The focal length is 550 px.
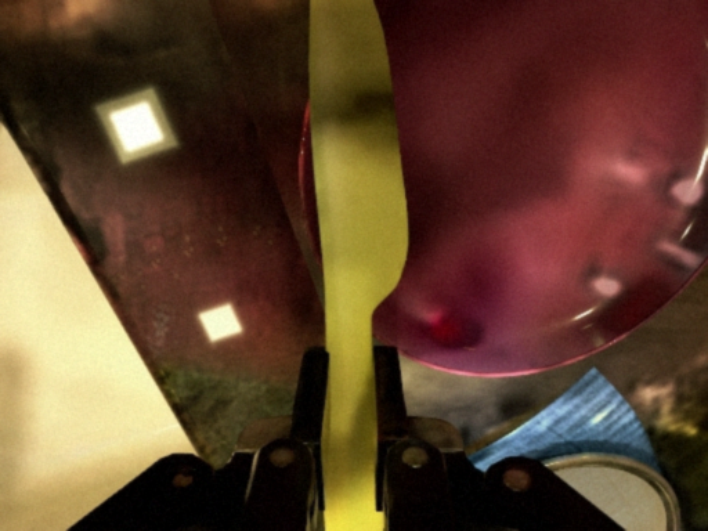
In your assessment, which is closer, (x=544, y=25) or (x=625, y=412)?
(x=544, y=25)

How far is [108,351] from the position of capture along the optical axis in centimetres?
47.8

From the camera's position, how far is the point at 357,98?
118 millimetres

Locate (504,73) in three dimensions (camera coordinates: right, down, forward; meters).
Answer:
(0.058, -0.074, 0.211)

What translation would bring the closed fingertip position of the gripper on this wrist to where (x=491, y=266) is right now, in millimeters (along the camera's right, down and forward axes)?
(63, -31, 93)

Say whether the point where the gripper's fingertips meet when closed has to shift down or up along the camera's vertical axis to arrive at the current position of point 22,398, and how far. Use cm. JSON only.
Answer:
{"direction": "down", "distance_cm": 8.7}

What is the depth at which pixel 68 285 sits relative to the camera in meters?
0.447

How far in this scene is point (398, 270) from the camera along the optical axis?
5.36 inches

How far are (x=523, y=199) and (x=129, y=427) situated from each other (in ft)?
1.417

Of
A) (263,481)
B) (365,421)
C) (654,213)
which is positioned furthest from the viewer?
(654,213)

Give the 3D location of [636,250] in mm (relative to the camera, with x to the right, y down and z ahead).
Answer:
(132, -7, 255)

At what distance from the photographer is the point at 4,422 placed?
1.634ft

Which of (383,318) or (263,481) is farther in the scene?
(383,318)

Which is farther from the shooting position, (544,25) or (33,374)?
(33,374)

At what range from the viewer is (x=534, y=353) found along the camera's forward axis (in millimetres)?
258

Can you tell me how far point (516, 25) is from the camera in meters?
0.204

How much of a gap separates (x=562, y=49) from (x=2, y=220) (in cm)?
40.8

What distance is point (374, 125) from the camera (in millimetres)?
120

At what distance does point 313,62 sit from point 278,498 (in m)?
0.086

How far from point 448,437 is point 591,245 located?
164 millimetres

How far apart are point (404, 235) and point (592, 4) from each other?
0.140 m

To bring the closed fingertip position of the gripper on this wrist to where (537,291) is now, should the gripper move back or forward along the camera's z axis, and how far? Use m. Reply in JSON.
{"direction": "forward", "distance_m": 0.103}

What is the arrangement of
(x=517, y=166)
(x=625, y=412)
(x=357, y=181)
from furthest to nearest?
1. (x=625, y=412)
2. (x=517, y=166)
3. (x=357, y=181)

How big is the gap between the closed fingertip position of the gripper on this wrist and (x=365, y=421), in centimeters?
1.3

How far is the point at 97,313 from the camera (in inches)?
18.14

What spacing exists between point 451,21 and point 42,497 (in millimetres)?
532

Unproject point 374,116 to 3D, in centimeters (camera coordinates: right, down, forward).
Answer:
(0.4, -3.2, 12.0)
